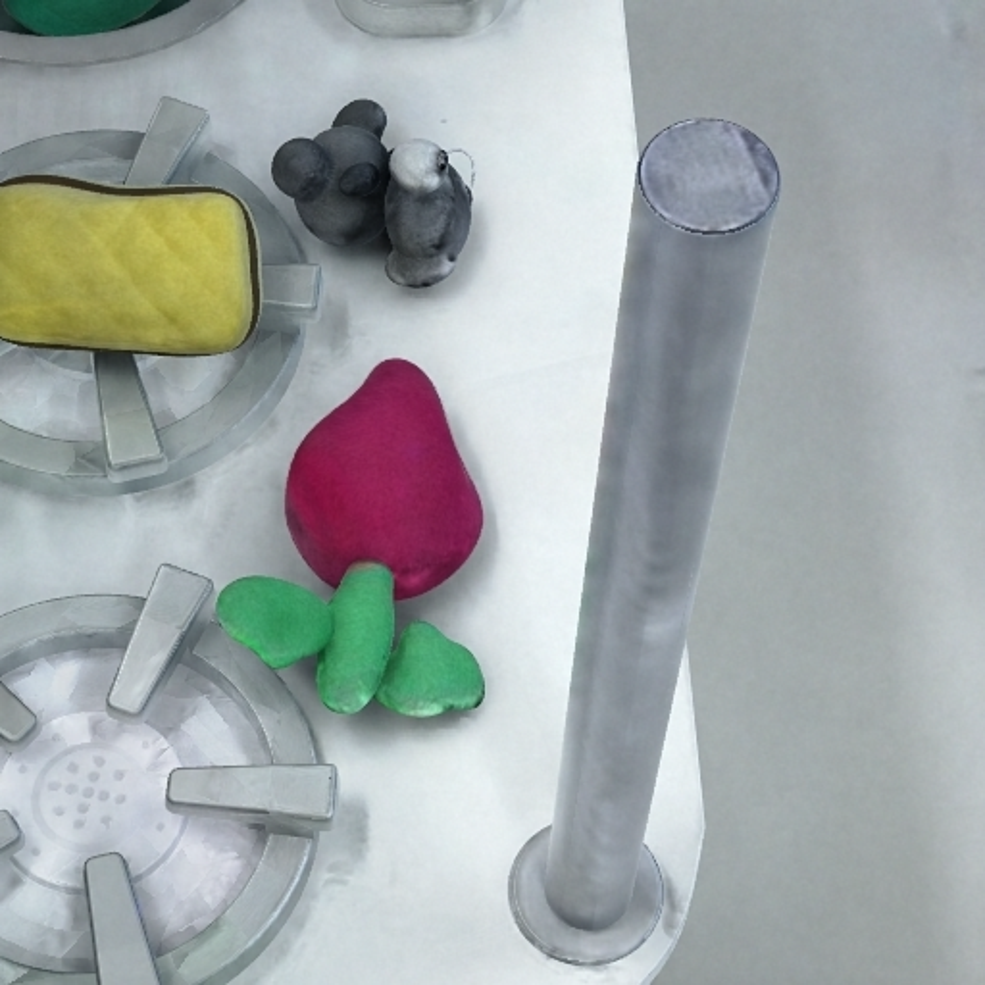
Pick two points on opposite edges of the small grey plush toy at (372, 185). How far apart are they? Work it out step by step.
Real size ≈ 6.4 cm
Endpoints: (289, 140), (467, 237)
Size in pixels = sqrt((467 - 289)^2 + (237 - 140)^2) = 203 px
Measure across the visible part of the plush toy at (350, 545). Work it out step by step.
Real size ≈ 9.7 cm
Endpoints: (350, 392), (350, 713)
Size in pixels = 713 - 392 = 321 px
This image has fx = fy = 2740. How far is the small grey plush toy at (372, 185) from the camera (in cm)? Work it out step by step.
Depth = focal length * real size / size in pixels = 2740 * 6.4 / 203 = 86.4 cm
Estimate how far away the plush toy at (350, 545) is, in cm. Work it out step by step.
Depth = focal length * real size / size in pixels = 2740 * 9.7 / 321 = 82.8 cm
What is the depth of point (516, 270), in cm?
88.8
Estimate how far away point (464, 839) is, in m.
0.793
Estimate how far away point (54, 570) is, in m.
0.832
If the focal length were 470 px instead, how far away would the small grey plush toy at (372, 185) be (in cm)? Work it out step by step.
Depth = focal length * real size / size in pixels = 470 * 6.4 / 203 = 14.8 cm
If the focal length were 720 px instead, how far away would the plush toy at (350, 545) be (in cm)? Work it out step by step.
Depth = focal length * real size / size in pixels = 720 * 9.7 / 321 = 21.8 cm
